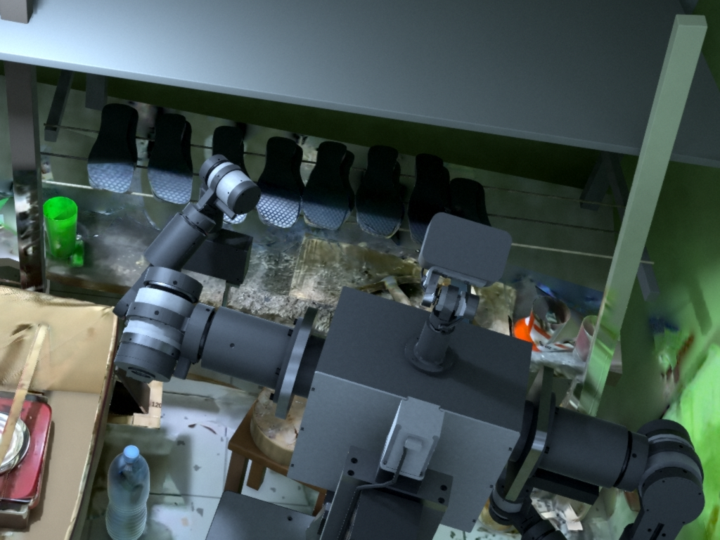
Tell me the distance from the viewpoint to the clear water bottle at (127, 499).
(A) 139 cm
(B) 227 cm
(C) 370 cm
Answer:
B
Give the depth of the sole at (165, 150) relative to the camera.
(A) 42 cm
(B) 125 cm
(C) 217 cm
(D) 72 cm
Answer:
C
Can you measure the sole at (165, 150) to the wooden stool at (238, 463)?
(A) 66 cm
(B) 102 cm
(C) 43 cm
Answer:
A
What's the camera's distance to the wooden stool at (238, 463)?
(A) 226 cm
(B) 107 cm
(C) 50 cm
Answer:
A
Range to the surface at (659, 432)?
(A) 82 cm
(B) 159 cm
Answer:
B
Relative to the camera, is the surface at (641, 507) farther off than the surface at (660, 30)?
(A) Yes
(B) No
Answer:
B
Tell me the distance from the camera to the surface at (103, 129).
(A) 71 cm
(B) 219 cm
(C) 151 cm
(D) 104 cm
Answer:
B
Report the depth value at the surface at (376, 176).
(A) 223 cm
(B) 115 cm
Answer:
A
